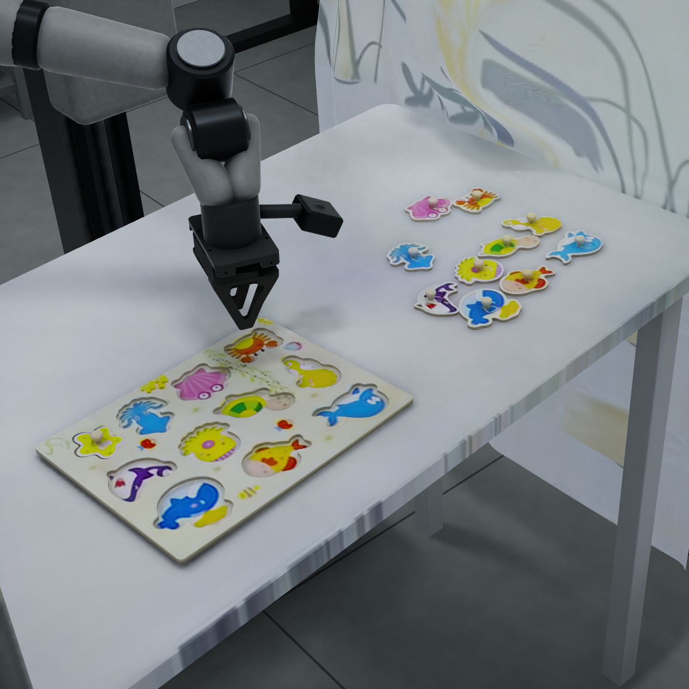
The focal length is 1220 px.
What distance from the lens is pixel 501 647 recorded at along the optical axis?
1.88 metres

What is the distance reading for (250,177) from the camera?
1.15m

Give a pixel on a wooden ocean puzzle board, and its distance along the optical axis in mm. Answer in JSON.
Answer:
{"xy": [268, 419], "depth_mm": 1186}

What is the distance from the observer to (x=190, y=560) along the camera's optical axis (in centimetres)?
104.9

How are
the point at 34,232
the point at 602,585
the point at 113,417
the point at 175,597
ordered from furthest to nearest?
the point at 34,232, the point at 602,585, the point at 113,417, the point at 175,597

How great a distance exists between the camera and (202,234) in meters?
1.20

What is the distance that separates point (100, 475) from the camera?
1.13 meters

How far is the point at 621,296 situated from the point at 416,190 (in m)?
0.34

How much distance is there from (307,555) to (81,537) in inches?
8.05

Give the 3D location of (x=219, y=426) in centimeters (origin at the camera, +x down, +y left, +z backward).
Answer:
(8.0, 12.2, -118.7)

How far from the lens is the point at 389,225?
1484 millimetres

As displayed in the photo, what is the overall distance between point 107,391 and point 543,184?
2.067 feet

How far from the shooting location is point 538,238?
1.43 m

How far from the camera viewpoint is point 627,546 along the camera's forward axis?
1650 millimetres

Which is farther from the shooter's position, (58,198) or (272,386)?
(58,198)

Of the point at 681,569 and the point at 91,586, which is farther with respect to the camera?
the point at 681,569

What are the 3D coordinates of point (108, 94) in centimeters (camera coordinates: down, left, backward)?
(-32.1, 30.3, -156.3)

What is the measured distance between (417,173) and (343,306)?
31.5 centimetres
